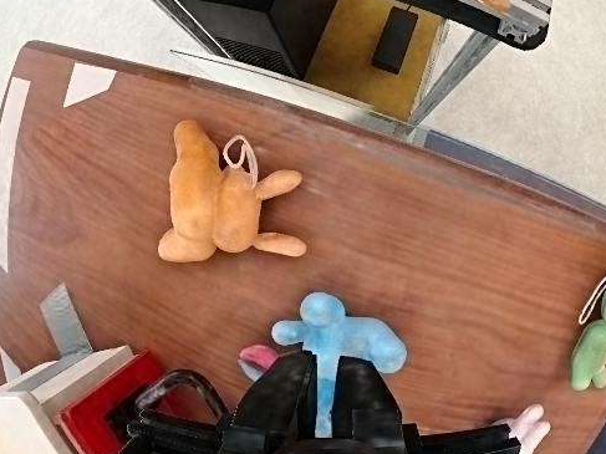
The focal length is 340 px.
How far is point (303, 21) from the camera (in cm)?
51.0
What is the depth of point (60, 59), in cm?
17.5
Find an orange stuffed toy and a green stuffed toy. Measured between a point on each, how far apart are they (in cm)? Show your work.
Orange stuffed toy: pixel (229, 205), depth: about 15.0 cm
Green stuffed toy: pixel (601, 346), depth: about 15.0 cm
Offset across the image: about 22.6 cm
Depth offset = 15.0 - 15.0 = 0.0 cm
Total distance = sqrt(offset across the image^2 + depth offset^2) = sqrt(22.6^2 + 0.0^2) = 22.6 cm
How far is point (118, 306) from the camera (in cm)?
17.5
